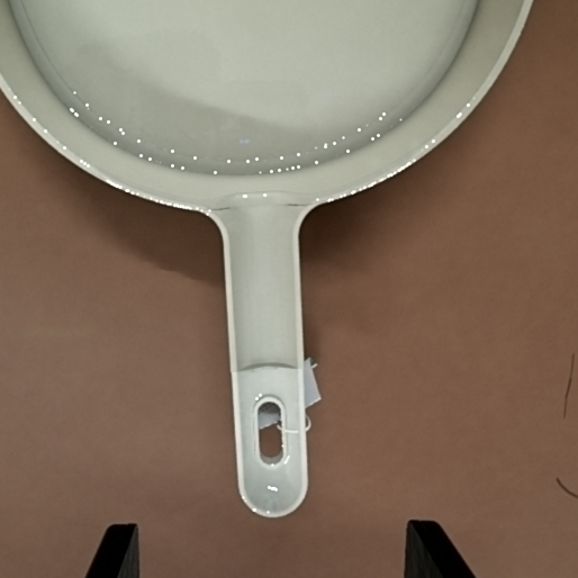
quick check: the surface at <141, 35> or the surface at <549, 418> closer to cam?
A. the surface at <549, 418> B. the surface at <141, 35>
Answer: B.
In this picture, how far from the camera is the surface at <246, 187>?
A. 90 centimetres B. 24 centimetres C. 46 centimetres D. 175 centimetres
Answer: B.
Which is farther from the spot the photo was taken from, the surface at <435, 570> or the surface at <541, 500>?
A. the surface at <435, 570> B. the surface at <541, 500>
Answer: B.
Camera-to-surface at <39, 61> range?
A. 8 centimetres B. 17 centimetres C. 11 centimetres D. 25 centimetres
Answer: D.
